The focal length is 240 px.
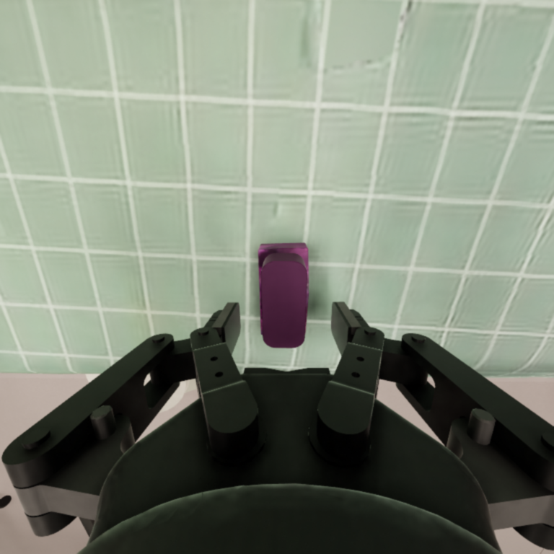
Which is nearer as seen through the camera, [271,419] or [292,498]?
[292,498]

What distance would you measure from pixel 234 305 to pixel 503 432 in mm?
121

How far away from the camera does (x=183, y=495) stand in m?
0.047

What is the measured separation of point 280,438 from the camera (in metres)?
0.059

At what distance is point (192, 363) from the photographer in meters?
0.105

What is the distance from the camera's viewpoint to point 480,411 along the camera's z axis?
0.212ft

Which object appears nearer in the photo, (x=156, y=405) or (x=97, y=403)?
(x=97, y=403)

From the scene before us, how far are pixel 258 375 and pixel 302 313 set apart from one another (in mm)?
64

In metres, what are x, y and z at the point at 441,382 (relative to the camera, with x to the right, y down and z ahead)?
(0.056, 0.036, 0.080)

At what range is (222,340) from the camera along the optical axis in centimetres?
11.8

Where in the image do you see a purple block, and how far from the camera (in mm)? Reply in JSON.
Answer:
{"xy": [287, 317], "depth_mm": 142}

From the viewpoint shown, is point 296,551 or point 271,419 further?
point 271,419

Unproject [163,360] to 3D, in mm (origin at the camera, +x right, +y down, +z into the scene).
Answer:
(-49, 36, 101)

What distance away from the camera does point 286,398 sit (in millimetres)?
71

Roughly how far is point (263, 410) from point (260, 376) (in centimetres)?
1.4

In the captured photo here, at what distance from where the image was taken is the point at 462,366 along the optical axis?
0.083m

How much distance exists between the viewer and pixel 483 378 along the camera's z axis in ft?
0.253

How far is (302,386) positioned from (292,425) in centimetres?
1.5
